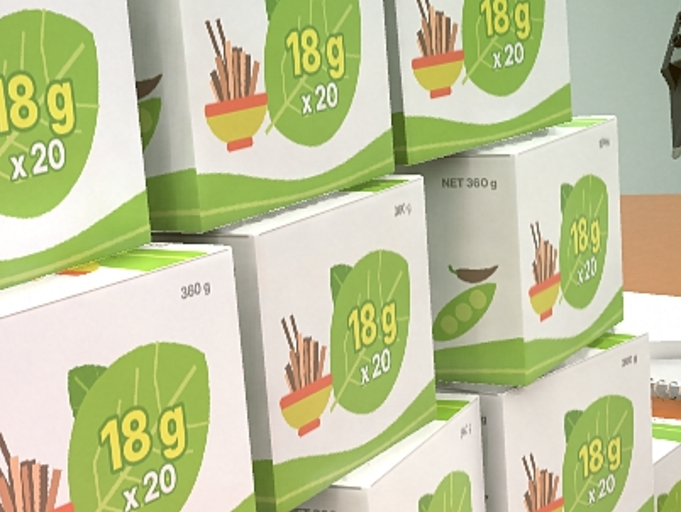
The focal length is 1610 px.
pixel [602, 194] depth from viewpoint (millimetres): 550
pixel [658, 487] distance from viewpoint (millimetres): 650
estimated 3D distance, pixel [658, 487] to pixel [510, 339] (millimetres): 185
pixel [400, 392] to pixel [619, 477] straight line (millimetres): 133
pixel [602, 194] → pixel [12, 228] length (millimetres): 267
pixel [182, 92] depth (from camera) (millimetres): 376
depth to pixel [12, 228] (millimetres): 333
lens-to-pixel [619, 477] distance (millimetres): 553
